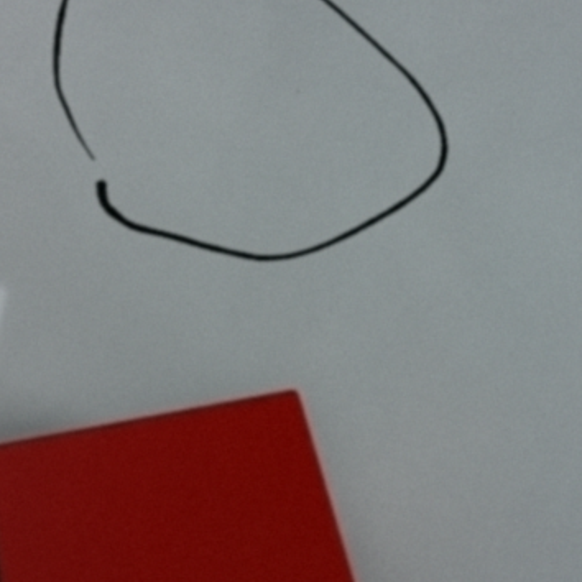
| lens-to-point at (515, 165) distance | 26.4 cm |
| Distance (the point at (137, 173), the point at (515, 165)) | 9.5 cm |
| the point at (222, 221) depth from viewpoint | 24.3 cm |
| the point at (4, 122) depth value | 24.9 cm |
